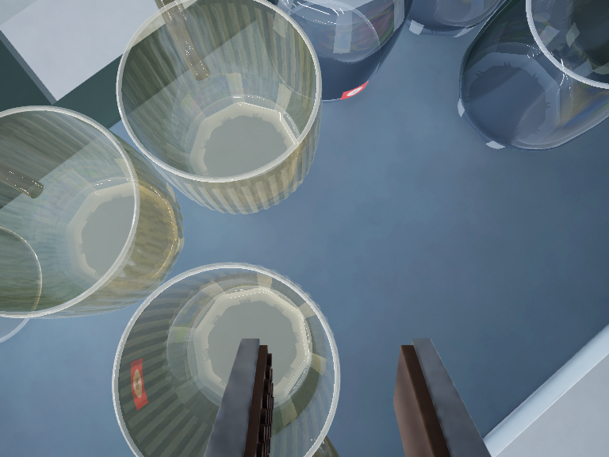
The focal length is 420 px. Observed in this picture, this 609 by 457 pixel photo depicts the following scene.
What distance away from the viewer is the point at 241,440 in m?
0.078

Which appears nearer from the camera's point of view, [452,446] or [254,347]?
[452,446]

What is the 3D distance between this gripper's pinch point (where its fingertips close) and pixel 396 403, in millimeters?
17

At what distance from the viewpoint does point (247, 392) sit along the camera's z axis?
0.088 m

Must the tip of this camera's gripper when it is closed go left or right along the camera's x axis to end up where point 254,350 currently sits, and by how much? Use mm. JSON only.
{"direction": "left", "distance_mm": 19}

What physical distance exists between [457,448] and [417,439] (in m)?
0.012

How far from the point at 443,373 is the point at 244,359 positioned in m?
0.044

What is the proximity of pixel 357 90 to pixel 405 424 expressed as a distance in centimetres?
21.4

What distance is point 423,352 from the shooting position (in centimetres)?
9.8

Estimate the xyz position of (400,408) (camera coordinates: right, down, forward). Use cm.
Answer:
(2.3, 4.4, 10.3)

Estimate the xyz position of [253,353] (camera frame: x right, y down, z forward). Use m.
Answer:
(-0.012, 0.029, 0.098)

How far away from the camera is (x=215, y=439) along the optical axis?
7.8 cm

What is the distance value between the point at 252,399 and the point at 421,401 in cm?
3.5

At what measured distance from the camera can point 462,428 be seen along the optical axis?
8.0cm

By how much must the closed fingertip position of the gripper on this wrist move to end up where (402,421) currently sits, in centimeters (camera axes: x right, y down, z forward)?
(1.5, 0.9, -0.6)

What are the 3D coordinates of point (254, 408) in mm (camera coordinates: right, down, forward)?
(-10, 36, 85)

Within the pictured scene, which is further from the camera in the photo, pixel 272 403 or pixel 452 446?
pixel 272 403

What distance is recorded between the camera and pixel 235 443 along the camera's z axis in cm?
7.7

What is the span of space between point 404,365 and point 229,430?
1.66 inches

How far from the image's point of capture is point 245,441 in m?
0.078

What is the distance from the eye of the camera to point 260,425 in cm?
8.3

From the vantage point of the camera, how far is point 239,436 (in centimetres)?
7.8
